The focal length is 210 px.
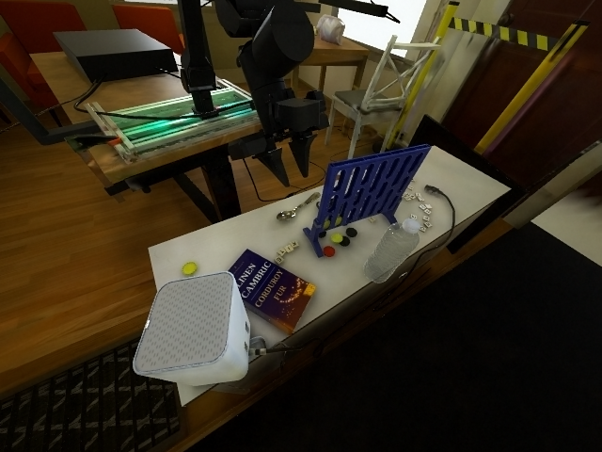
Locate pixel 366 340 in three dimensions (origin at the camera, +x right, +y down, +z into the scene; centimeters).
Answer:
(31.3, 54.7, 99.4)

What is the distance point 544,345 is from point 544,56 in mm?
1599

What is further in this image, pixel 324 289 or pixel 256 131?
pixel 256 131

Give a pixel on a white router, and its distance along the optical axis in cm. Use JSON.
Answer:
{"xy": [197, 325], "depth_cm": 23.3}

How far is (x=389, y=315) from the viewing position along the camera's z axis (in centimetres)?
107.7

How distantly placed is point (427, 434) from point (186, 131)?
1374 millimetres

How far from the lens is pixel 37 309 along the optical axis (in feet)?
3.156

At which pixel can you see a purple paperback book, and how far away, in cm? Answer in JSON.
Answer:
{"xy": [252, 281], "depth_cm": 45.6}

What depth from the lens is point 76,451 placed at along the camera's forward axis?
0.732 m

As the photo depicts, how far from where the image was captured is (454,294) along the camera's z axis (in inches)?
46.69

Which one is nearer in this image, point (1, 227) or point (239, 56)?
point (239, 56)

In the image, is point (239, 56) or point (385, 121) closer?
point (239, 56)

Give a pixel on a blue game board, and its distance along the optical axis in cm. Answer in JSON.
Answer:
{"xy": [409, 160], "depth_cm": 46.6}

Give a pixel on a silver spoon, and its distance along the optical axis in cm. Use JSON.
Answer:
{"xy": [285, 215], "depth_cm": 62.2}

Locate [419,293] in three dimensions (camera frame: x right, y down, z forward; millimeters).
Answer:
(666, 379, 1171)

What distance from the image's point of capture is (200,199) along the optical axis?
1337 mm

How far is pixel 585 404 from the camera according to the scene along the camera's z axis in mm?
904

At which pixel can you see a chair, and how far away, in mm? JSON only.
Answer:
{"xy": [373, 104], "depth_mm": 1648}

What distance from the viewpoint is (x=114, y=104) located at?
76.5 centimetres

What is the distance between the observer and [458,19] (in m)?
1.362

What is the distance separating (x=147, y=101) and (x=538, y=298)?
7.274 ft

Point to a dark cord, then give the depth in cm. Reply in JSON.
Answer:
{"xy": [431, 189], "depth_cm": 74.4}

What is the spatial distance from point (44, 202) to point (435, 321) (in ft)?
8.118
